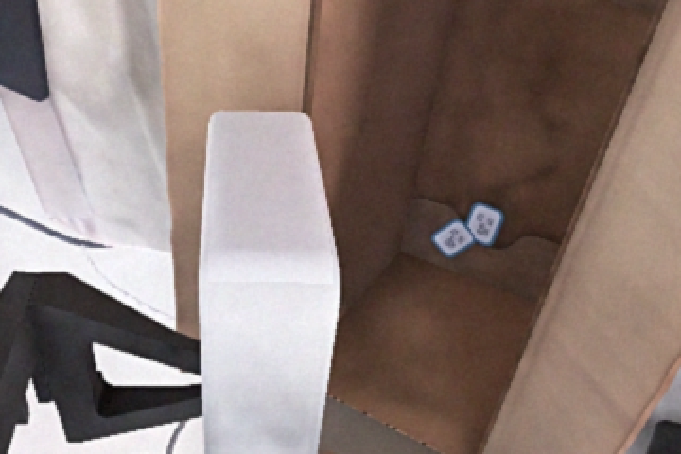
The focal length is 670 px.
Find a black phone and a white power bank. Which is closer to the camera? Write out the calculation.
Black phone: at (14, 57), depth ≈ 53.1 cm
White power bank: at (248, 324), depth ≈ 11.2 cm
Depths: 11.2 < 53.1
Answer: white power bank
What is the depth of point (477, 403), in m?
0.320
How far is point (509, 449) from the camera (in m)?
0.255
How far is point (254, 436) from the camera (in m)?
0.131
